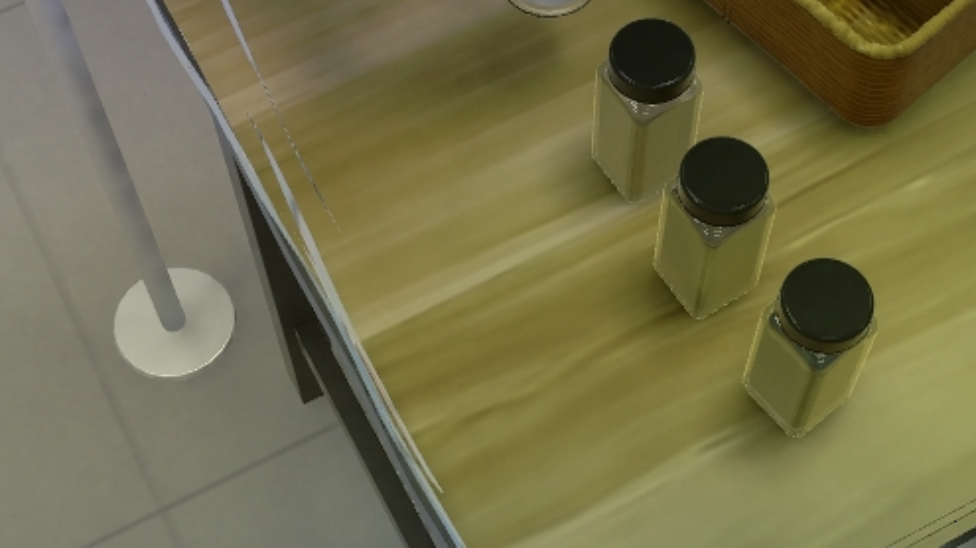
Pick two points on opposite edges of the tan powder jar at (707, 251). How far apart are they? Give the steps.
Real size ≈ 5.4 cm
Edges: (656, 241), (762, 262)
Size in the image = sqrt((762 - 656)^2 + (262 - 241)^2) = 108 px
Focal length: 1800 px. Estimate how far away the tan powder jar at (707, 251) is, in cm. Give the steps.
Depth = focal length * real size / size in the image = 1800 * 5.4 / 108 = 90.0 cm
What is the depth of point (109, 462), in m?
1.687
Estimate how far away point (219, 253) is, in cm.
179.2
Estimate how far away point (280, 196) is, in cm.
96.4
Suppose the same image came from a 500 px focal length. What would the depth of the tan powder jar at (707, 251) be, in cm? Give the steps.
Depth = focal length * real size / size in the image = 500 * 5.4 / 108 = 25.0 cm
